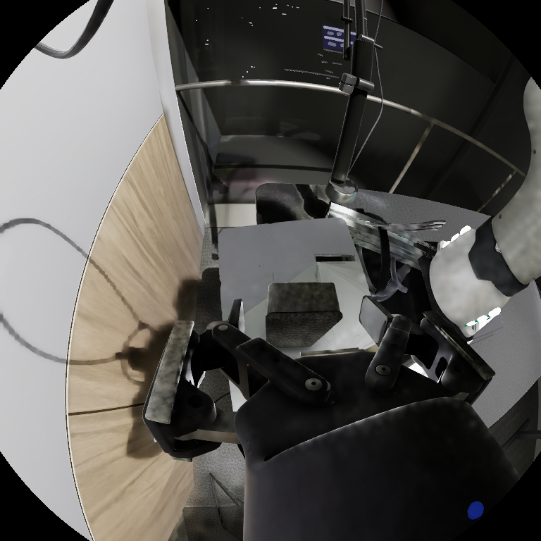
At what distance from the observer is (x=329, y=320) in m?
0.149

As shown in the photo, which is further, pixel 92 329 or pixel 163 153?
pixel 163 153

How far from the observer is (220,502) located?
73.2 centimetres

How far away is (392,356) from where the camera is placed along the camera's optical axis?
7.6cm

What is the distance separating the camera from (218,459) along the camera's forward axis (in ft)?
2.842

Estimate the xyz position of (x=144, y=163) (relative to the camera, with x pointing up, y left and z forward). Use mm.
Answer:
(314, 372, 535)

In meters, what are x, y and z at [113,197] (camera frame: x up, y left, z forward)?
(0.166, 0.358, 0.404)

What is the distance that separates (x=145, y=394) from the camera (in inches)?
20.35

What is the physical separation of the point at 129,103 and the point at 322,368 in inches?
26.32

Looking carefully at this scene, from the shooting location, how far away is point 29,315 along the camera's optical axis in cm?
17.7

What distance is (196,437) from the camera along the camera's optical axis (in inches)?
2.38

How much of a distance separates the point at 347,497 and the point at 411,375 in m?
0.070

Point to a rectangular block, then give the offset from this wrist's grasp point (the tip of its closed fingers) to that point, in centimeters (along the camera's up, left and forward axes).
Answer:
(313, 313), offset (-0.5, -0.4, -2.4)

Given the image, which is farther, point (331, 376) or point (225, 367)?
point (225, 367)

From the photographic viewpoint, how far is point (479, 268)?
21.2cm

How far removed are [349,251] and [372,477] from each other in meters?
0.313

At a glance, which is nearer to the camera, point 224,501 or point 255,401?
point 255,401

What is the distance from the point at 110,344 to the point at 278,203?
484mm
